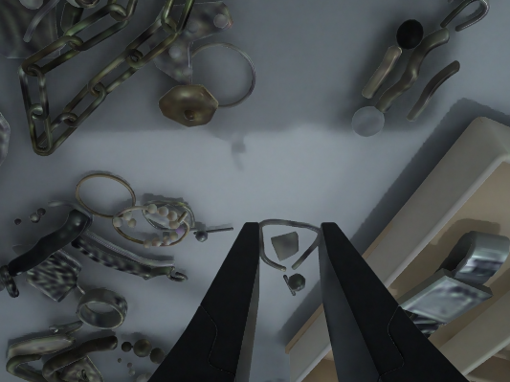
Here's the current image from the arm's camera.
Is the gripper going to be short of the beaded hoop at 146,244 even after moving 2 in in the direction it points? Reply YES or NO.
NO
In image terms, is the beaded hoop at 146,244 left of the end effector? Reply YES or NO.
YES
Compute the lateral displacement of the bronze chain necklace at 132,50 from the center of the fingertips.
left: 4.4 cm
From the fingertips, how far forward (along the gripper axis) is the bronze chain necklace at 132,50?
3.8 cm
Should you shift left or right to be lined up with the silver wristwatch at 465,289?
right
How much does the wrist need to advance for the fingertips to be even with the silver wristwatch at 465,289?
2.1 cm
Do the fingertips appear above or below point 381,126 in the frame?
below
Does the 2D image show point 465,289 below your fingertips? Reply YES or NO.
YES
